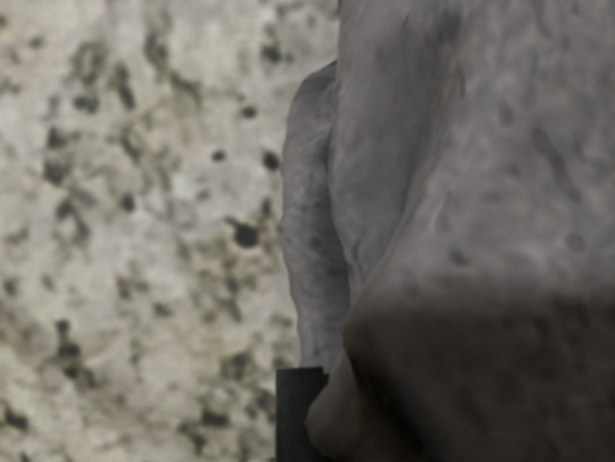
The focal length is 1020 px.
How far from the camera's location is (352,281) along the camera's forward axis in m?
0.158

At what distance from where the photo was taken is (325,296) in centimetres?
17.4

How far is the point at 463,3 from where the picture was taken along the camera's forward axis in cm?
12.7

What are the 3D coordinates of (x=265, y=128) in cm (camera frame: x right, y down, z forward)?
(-0.8, -2.0, 19.8)

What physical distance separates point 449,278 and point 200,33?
86 millimetres

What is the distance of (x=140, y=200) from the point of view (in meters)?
0.201

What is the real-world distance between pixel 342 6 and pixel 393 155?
0.023 metres

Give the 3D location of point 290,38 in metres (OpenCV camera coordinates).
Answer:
(-0.003, -0.036, 0.193)

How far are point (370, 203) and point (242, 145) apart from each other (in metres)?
0.054

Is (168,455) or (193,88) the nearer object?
(193,88)

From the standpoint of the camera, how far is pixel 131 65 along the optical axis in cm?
19.4

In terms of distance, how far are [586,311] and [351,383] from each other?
31mm

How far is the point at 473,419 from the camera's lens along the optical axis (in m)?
0.134

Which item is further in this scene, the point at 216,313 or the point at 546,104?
the point at 216,313

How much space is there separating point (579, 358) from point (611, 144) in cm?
2.8

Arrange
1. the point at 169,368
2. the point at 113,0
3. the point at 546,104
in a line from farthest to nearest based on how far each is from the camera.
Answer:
1. the point at 169,368
2. the point at 113,0
3. the point at 546,104

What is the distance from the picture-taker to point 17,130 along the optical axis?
0.197 metres

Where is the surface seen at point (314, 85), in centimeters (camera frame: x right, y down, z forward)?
(0.1, -2.5, 17.8)

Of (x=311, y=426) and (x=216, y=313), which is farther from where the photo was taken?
(x=216, y=313)

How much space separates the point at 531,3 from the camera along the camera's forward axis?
0.121 m

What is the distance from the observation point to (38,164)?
0.199m

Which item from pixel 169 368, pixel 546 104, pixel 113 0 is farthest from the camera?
pixel 169 368
